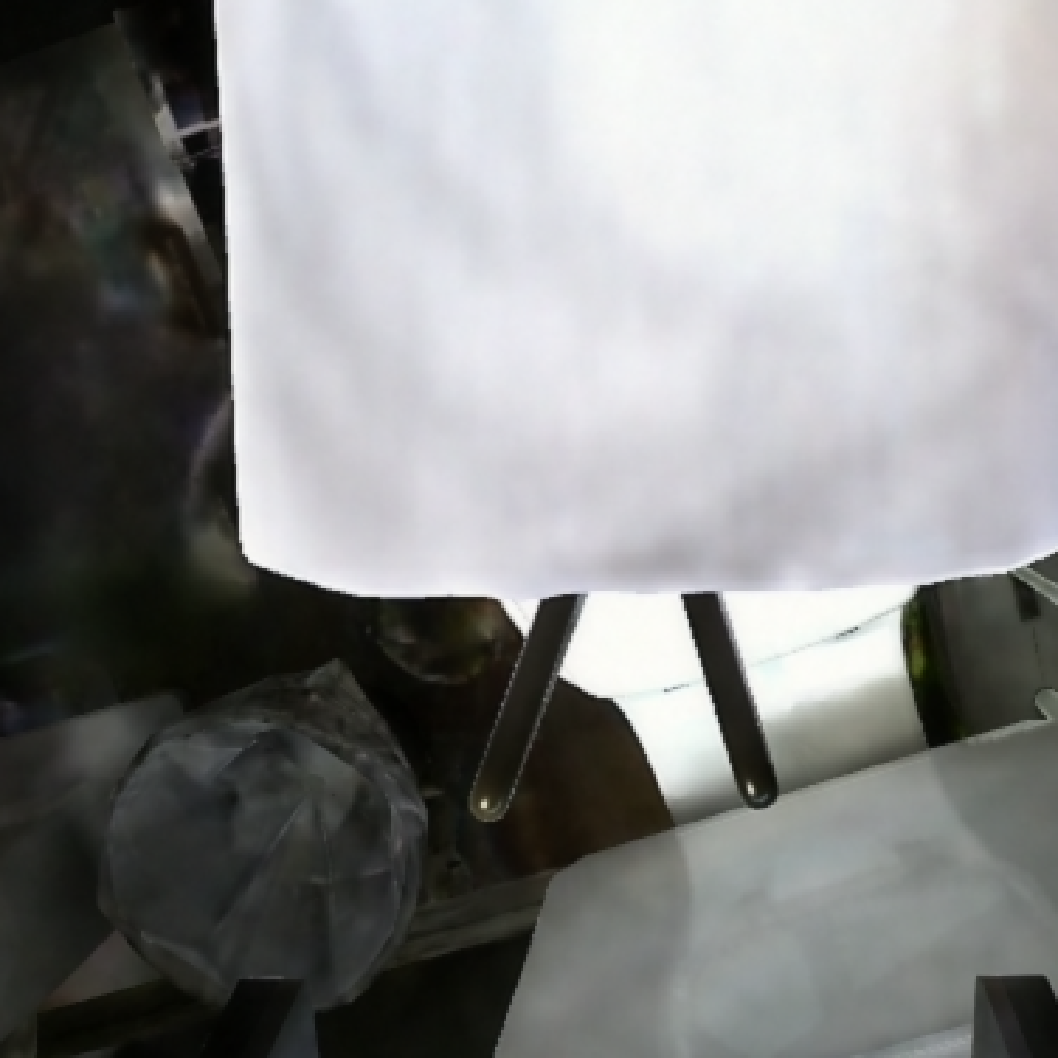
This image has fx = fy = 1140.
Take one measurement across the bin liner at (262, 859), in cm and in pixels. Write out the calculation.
True span ≈ 28.7 cm
Edges: (124, 937), (413, 776)
Apparent span = √((413 - 124)² + (937 - 776)²) = 331 px
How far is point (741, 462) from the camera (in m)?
0.123
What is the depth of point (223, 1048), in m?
0.116
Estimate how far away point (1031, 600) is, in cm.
107.6
